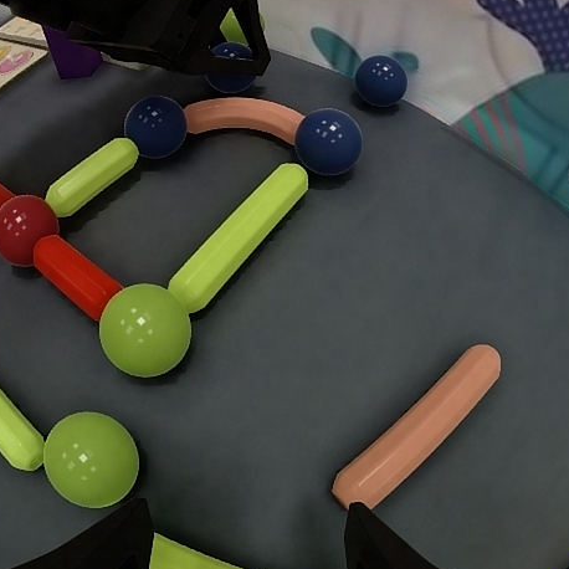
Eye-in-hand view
In this photo, of the point at <321, 244> and the point at <403, 372>, the one closer to the camera is the point at <403, 372>.
In this photo, of the point at <218, 295> and the pink stick at pixel <475, 372>, the one closer to the camera is the pink stick at pixel <475, 372>.
In this photo, of the point at <495, 273> and the point at <8, 517>, the one closer to the camera is the point at <8, 517>.
The picture puts the red stick at pixel <75, 271> at a depth of 0.137 meters.
The picture puts the point at <278, 445> at a depth of 0.136 meters.
In camera coordinates, the point at <237, 539> has a depth of 0.119 meters.
The 3D distance between the pink stick at pixel <475, 372> and the red stick at pixel <75, 271> comes to 0.166 meters.
